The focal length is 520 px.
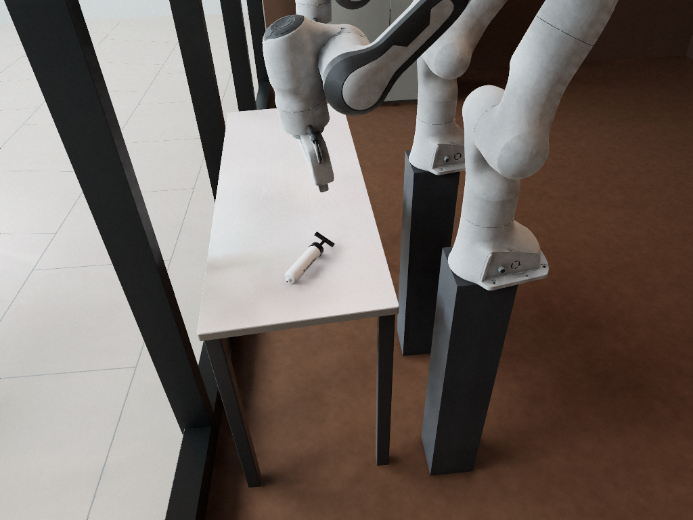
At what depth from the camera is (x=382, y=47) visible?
0.759 metres

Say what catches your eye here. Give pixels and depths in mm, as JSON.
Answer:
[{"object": "white air pump", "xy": [317, 250], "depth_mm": 1325}]

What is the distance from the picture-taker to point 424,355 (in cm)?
206.5

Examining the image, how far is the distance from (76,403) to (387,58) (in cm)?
178.8

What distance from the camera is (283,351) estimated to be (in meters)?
2.105

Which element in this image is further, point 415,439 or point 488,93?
point 415,439

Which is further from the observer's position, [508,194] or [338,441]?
[338,441]

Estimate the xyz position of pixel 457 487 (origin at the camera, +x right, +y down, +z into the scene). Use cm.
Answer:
(35.0, 72.1, 164.8)

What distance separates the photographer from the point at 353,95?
780mm

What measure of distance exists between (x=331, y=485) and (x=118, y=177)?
114.2 centimetres

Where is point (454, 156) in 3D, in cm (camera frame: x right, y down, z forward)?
(31.7, -30.3, 152.9)

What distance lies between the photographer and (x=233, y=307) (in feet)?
4.002

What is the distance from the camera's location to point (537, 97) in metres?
0.893

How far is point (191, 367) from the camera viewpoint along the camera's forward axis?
5.045 feet

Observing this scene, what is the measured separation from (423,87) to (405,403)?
1099 millimetres

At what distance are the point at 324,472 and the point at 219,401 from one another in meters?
0.453

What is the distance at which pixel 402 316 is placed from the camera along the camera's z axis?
1.994 meters

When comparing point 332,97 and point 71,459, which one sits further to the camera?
point 71,459
